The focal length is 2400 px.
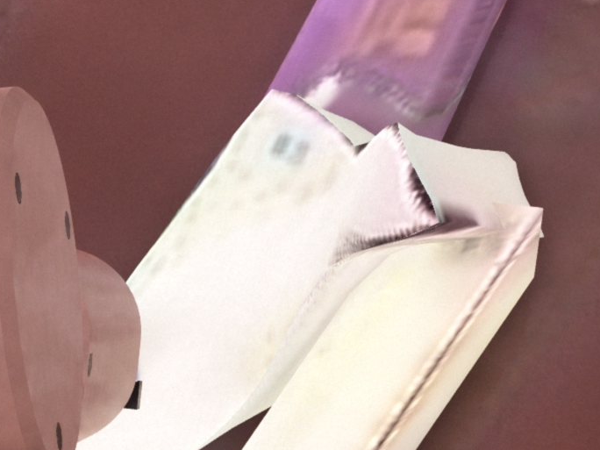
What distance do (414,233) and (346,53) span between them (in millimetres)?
139

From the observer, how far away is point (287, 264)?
2.343 ft

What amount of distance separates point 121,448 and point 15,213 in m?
0.35

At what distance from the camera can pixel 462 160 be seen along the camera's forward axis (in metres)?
0.75

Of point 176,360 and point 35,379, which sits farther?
point 176,360

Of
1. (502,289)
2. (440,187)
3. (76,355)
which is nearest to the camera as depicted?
(76,355)

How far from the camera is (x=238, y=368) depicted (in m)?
0.70

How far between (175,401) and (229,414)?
0.02 meters

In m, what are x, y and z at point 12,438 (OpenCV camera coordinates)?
(-0.040, 0.030, 0.338)

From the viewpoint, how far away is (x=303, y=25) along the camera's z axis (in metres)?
0.81

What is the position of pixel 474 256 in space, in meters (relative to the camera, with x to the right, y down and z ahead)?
(0.053, 0.010, 0.736)

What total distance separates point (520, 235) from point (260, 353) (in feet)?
0.31

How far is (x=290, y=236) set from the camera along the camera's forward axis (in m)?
0.72

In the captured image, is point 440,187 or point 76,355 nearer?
point 76,355

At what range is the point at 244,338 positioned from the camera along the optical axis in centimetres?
70.7

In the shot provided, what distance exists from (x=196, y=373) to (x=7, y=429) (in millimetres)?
366

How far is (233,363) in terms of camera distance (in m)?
0.70

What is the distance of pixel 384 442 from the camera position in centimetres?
70.7

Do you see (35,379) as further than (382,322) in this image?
No

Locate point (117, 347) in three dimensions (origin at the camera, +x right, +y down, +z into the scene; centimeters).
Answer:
(-4.2, 2.8, 54.8)

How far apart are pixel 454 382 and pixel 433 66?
0.11 metres

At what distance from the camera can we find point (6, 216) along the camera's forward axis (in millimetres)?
332

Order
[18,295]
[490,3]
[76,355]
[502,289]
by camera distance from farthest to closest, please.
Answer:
[490,3], [502,289], [76,355], [18,295]
